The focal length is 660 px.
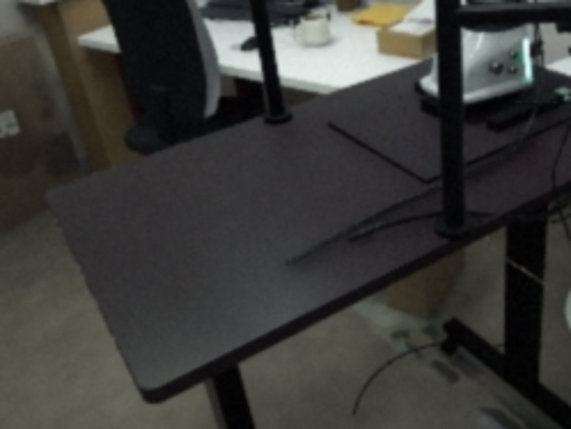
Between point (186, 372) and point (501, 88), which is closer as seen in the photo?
point (186, 372)

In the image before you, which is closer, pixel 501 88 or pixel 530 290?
pixel 501 88

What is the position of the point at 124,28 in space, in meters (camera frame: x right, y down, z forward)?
(-0.571, -0.673, 2.419)

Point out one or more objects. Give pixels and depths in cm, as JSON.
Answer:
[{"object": "long cardboard box", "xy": [420, 35], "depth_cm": 206.7}]

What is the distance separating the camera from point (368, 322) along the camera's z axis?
2.205m

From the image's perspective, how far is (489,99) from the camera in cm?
121.0

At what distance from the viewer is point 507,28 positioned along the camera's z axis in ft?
3.730

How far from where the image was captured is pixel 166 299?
905 millimetres

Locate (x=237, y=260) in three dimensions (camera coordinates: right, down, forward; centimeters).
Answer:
(-6.6, 6.4, 95.3)

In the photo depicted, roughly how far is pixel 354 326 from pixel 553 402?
28.09 inches

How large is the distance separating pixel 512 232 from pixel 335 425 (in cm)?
76.7

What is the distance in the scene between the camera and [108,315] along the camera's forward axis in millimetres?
897

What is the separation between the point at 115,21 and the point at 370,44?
93.0 cm

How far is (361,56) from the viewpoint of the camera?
2.218m

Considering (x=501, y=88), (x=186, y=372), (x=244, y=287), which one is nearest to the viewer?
(x=186, y=372)

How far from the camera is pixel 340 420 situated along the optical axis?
74.25 inches

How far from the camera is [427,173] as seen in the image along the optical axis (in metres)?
1.056

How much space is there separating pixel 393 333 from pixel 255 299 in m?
1.355
